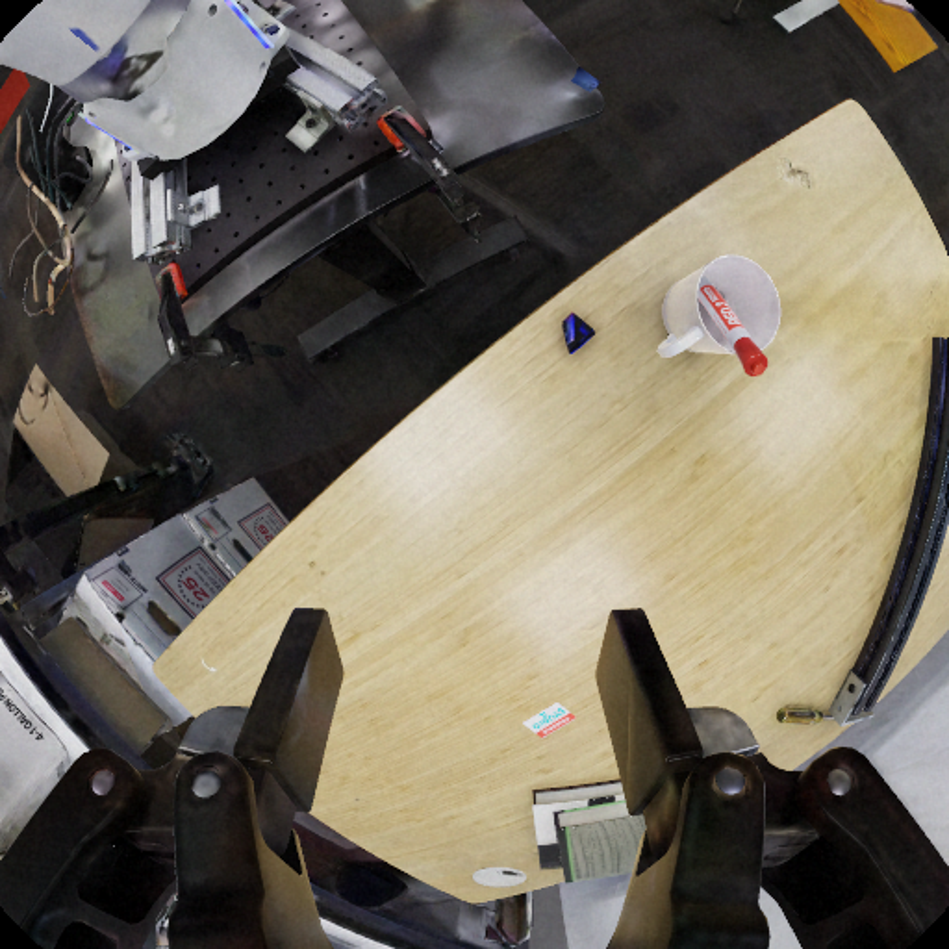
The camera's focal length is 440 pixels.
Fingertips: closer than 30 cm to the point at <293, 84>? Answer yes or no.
No

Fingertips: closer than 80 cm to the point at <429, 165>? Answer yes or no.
Yes

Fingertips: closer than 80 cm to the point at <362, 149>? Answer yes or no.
Yes

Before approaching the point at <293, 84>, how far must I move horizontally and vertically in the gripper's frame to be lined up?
Left by 15.1 cm / up by 27.1 cm

